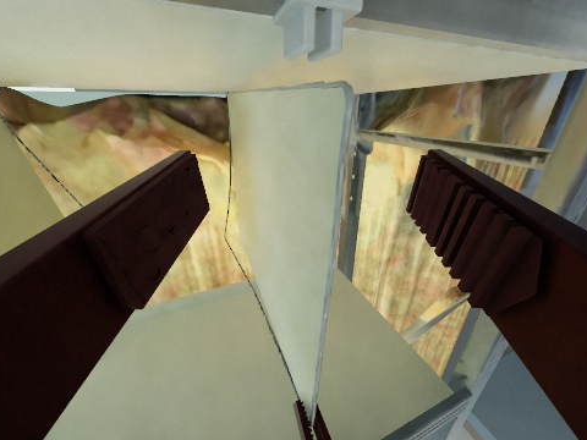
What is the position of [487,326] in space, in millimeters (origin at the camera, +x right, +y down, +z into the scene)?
(271, 147, 309)

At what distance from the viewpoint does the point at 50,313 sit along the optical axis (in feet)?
0.117

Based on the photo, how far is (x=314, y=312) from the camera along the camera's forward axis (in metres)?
0.174

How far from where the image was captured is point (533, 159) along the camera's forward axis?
23.9 cm

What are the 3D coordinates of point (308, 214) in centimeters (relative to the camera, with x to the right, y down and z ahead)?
(1.2, -0.4, 15.8)

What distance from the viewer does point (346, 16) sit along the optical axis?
3.26 inches

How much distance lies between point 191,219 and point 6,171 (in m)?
0.427

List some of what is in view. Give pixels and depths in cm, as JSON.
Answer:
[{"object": "light grey shelf clip", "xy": [295, 14], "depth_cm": 8.1}]

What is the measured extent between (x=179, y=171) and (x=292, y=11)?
0.222ft

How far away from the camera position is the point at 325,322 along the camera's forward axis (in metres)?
0.155

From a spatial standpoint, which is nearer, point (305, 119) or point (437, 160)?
point (437, 160)

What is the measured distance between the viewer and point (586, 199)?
22.4 cm

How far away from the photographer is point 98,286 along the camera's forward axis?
44 millimetres

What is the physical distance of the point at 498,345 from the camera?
30.7cm

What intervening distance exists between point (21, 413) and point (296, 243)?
162 mm

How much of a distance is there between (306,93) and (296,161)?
44 mm

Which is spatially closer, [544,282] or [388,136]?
[544,282]

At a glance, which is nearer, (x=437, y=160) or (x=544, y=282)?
(x=544, y=282)
